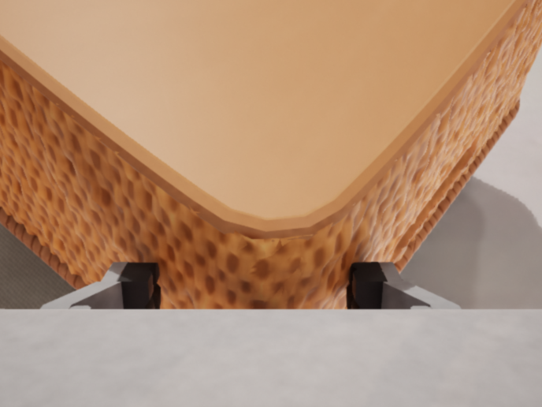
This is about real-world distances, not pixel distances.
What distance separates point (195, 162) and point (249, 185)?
0.017 meters

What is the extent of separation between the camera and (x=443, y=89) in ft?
0.578

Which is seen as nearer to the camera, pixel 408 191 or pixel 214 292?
pixel 214 292

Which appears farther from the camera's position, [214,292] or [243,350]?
[214,292]

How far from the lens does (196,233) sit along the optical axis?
0.149 m

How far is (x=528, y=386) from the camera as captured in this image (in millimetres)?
106

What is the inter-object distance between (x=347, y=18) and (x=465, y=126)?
0.243 feet

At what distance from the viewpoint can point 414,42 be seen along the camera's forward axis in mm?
192

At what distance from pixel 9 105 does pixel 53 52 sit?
3.6cm

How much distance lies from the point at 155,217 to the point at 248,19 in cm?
8.1

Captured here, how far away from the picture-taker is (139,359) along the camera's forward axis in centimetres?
11.3

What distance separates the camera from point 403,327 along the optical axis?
0.125 m

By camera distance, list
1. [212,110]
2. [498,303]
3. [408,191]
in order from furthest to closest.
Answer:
[498,303] → [408,191] → [212,110]

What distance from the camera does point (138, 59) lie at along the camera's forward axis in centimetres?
17.6

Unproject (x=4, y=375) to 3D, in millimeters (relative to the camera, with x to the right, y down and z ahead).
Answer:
(-53, 34, 108)

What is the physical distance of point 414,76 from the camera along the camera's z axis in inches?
7.09

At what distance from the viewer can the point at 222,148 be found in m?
0.154

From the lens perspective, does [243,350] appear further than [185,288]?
No

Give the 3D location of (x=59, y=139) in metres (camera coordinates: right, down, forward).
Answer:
(-0.070, -0.021, 0.181)

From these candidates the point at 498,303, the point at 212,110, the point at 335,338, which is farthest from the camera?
the point at 498,303

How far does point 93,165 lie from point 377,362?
10.9cm

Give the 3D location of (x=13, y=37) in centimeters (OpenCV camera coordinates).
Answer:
(-8.5, -5.5, 18.0)

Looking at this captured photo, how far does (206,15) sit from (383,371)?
13.9 centimetres
